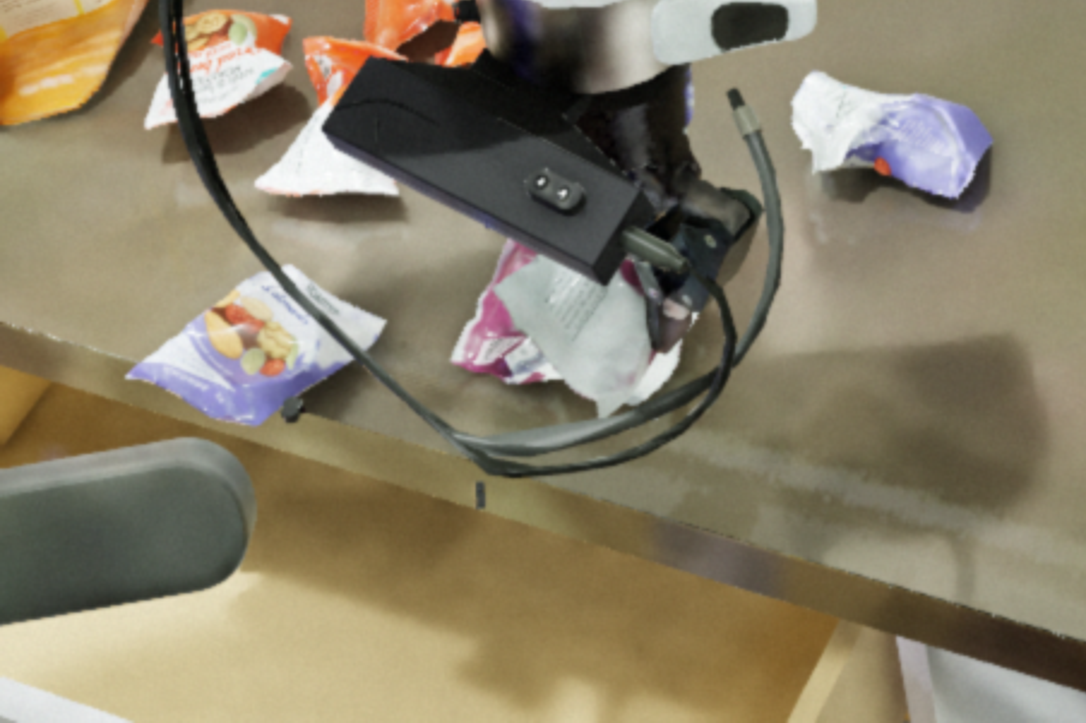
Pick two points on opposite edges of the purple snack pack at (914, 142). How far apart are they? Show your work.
Actual size: about 9.5 cm
Opposite edges: (793, 117), (982, 156)
Size in the image = sqrt((982 - 793)^2 + (156 - 117)^2) = 193 px
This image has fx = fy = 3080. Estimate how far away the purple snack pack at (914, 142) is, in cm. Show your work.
Distance from the camera = focal length * actual size / size in the image = 3080 * 9.5 / 193 = 151.6 cm
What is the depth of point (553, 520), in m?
1.428
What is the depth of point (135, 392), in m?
1.513
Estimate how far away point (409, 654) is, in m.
1.563
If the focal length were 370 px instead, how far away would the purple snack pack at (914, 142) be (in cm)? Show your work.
Distance from the camera = focal length * actual size / size in the image = 370 * 9.5 / 193 = 18.2 cm
